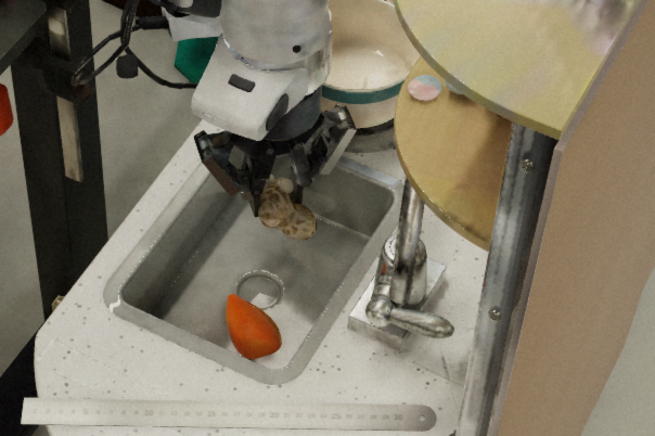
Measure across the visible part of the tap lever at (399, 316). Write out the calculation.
Real size ≈ 6.4 cm
Edges: (370, 298), (436, 338)
Size in the image = √((436 − 370)² + (338 − 298)²) = 77 px
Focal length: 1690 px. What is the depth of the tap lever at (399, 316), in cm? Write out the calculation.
Depth = focal length × real size ÷ size in the image = 1690 × 6.4 ÷ 77 = 140.5 cm
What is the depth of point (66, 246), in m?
1.867
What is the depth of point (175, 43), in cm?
241.4
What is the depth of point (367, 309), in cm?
137.6
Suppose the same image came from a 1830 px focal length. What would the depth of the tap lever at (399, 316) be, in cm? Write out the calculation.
Depth = focal length × real size ÷ size in the image = 1830 × 6.4 ÷ 77 = 152.1 cm
